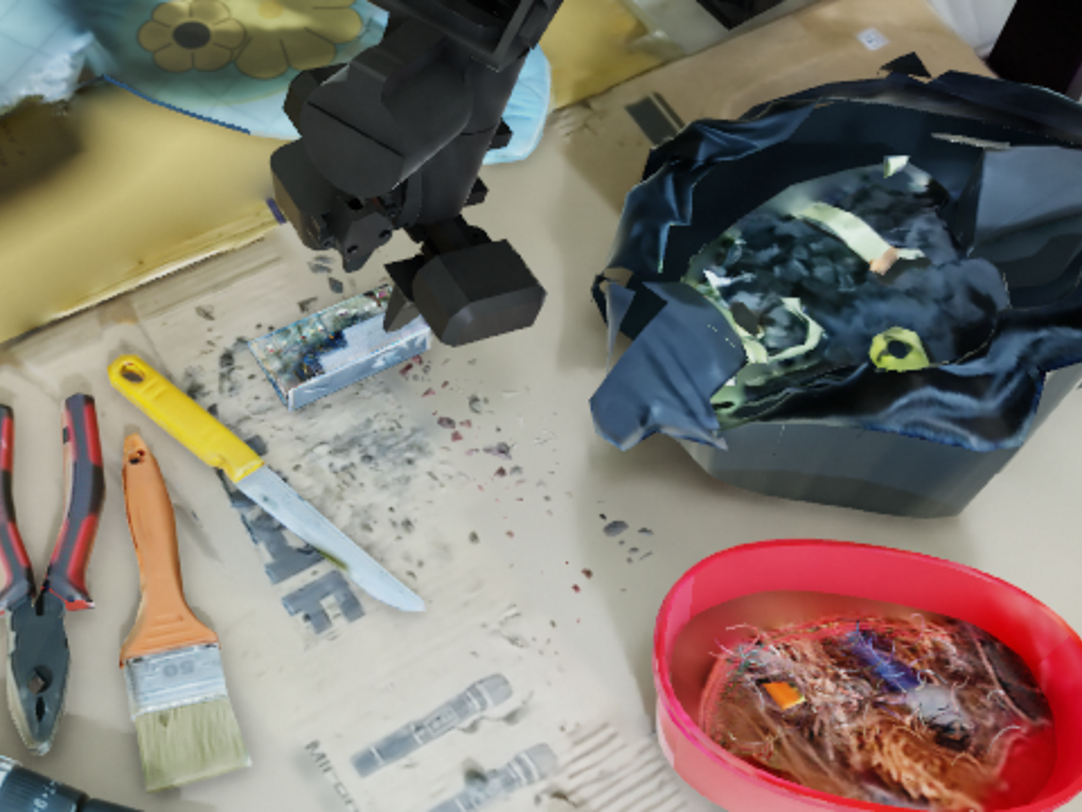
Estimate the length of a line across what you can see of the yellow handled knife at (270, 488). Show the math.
Actual size ≈ 23.8 cm
Endpoints: (112, 361), (422, 610)
Apparent size = √((422 - 112)² + (610 - 361)²) = 398 px
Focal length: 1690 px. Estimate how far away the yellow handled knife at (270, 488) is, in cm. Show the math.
Distance = focal length × actual size / apparent size = 1690 × 23.8 / 398 = 101.1 cm
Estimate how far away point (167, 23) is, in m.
1.145
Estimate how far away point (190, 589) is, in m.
0.930
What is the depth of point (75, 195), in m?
1.076
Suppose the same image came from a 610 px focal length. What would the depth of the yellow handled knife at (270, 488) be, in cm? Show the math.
Distance = focal length × actual size / apparent size = 610 × 23.8 / 398 = 36.5 cm
